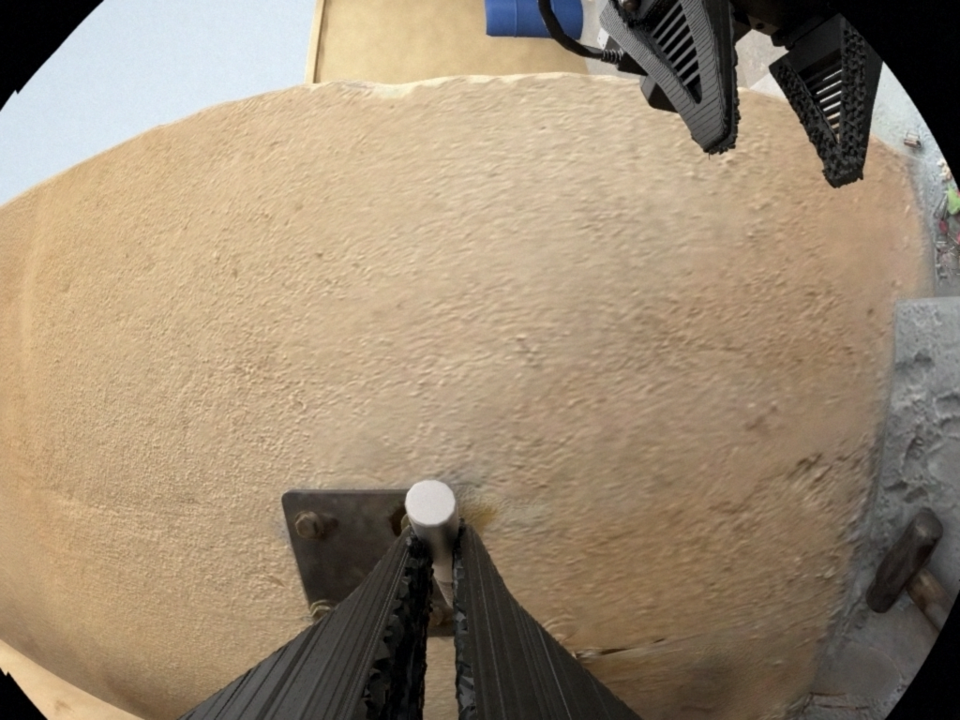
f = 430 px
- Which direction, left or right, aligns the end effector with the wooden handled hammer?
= right
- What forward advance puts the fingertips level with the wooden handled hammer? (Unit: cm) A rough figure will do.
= 5
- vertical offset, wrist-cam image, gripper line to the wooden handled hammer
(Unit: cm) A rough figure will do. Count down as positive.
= +19
